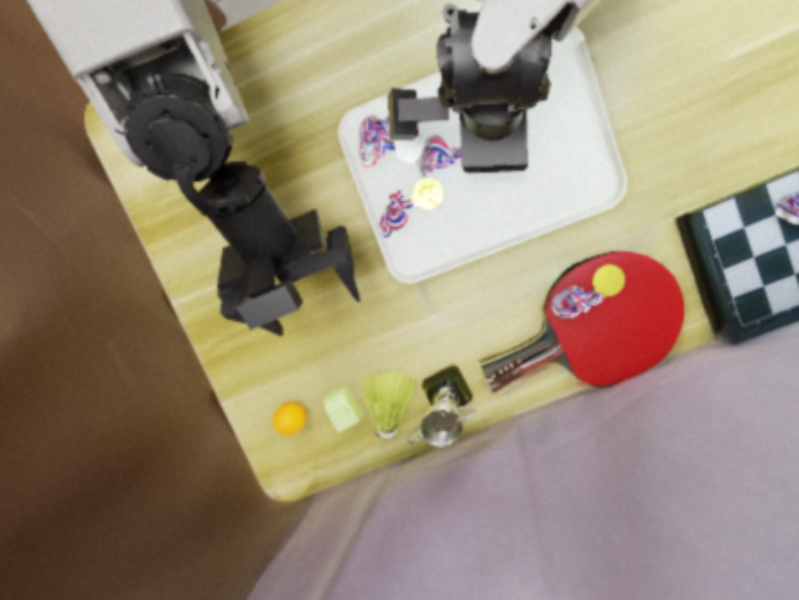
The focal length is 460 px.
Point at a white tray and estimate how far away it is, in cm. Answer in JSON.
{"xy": [548, 194], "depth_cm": 57.4}
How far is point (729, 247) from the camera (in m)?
0.536
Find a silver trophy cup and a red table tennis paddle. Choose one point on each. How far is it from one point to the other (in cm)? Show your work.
Silver trophy cup: at (446, 397), depth ~ 57.4 cm
Red table tennis paddle: at (616, 356), depth ~ 59.2 cm
Offset across the image ~ 22.7 cm
Depth offset = 59.2 - 57.4 = 1.8 cm
Straight-line distance = sqrt(offset across the image**2 + depth offset**2) = sqrt(22.7**2 + 1.8**2) = 22.8 cm
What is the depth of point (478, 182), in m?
0.577
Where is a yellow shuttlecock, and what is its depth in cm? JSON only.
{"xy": [395, 397], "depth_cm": 63.1}
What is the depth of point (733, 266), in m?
0.539
